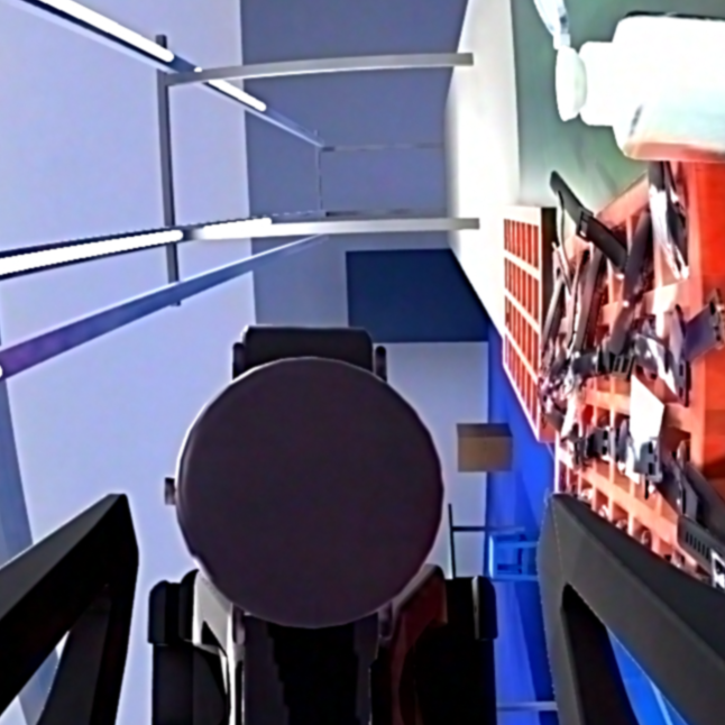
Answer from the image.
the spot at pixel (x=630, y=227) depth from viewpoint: 53.8cm.
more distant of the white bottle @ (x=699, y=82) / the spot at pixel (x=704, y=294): The spot at pixel (x=704, y=294).
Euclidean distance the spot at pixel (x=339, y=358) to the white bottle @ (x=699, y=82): 26.3cm.
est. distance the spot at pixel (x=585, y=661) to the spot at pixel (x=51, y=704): 7.6cm.
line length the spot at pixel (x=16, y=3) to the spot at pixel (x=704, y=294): 159.3cm.
